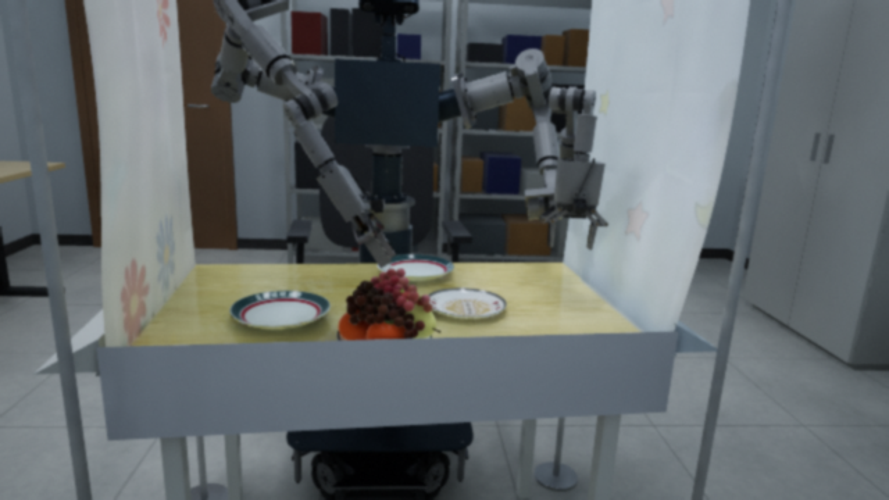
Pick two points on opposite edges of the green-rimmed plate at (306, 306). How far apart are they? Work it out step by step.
Real span ≈ 19.6 cm
Opposite edges: (229, 309), (329, 309)
Apparent span = 329 - 229 = 100 px
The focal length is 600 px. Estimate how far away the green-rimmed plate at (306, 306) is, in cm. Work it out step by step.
Depth = focal length · real span / apparent span = 600 · 19.6 / 100 = 117.6 cm
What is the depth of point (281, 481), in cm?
187.5
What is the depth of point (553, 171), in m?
1.516
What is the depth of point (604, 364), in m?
1.110
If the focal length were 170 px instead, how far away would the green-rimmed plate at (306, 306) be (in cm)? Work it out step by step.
Depth = focal length · real span / apparent span = 170 · 19.6 / 100 = 33.3 cm
